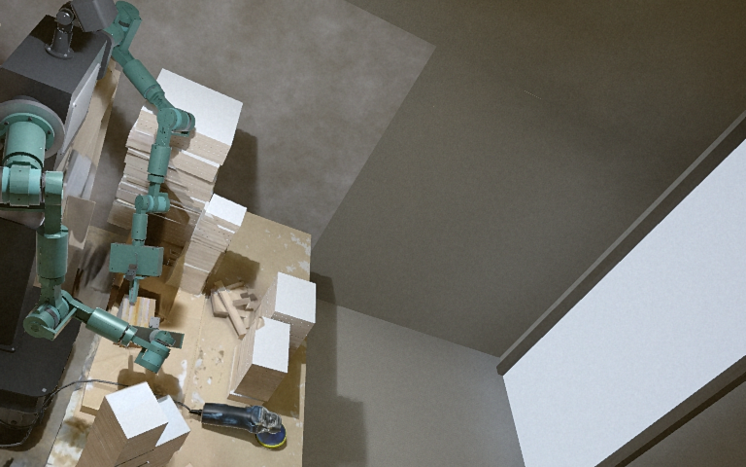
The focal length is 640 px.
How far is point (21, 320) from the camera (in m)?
2.283
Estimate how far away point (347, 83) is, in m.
2.883
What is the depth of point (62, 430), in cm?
177.5
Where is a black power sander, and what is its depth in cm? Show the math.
Position in the image: (220, 413)
Edges: (204, 403), (286, 435)
Span in pixels = √((286 − 204)² + (435 − 403)²) = 88 px
Real span ≈ 28.8 cm
Depth = focal length × real span / span in pixels = 640 × 28.8 / 88 = 209.5 cm
